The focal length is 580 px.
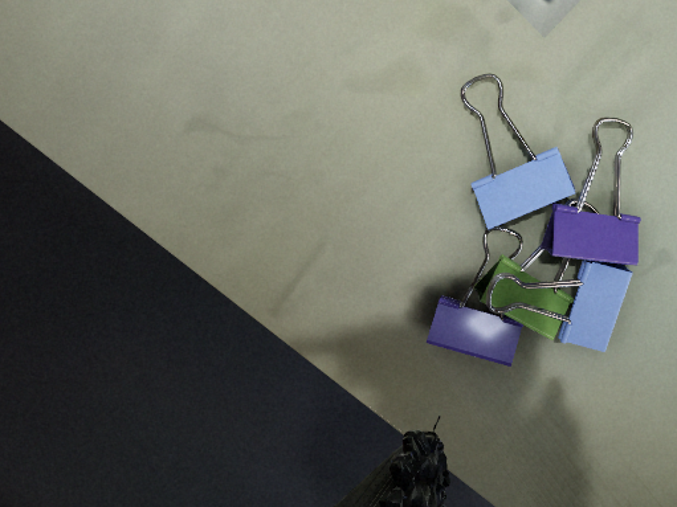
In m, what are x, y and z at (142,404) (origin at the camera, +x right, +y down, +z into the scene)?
(-0.173, 0.151, 0.695)

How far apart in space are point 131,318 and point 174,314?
0.139 ft

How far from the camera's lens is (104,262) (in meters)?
0.650

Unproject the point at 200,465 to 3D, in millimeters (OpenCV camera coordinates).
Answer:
(-121, 220, 700)

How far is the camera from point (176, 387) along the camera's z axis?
2.212 feet

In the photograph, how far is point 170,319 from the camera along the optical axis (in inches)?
25.56

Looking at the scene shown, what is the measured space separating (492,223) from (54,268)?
1.843ft

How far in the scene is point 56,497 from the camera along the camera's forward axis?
772 mm

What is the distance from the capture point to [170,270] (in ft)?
2.069

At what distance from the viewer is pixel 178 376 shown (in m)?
0.669

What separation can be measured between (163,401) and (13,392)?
0.495ft

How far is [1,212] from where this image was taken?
666 millimetres

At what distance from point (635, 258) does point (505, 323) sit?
5.4 centimetres

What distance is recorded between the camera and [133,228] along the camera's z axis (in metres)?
0.628

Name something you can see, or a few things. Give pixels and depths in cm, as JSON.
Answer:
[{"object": "light blue clip", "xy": [599, 315], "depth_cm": 18.7}, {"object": "purple clip", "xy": [565, 241], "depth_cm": 17.6}]
